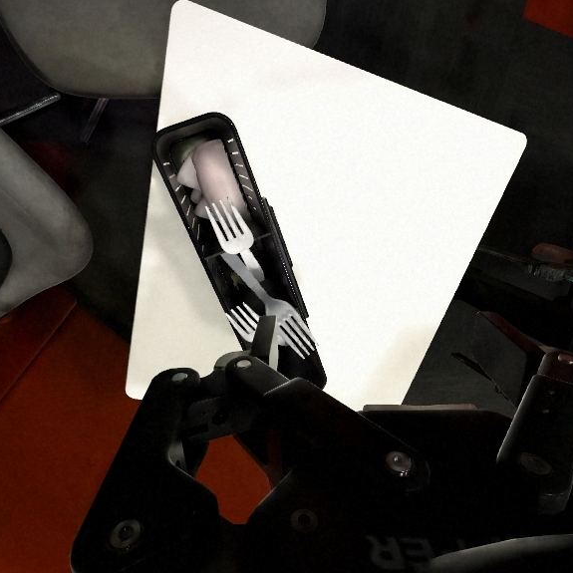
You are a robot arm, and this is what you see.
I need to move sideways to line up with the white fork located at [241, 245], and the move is eight centimetres left.
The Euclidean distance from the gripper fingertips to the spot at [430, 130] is thirty-four centimetres.
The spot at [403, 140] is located thirty-one centimetres from the end effector's fingertips.
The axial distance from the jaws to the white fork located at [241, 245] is twelve centimetres.
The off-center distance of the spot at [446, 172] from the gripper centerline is fifteen centimetres right.
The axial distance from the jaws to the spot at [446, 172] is thirty-one centimetres.
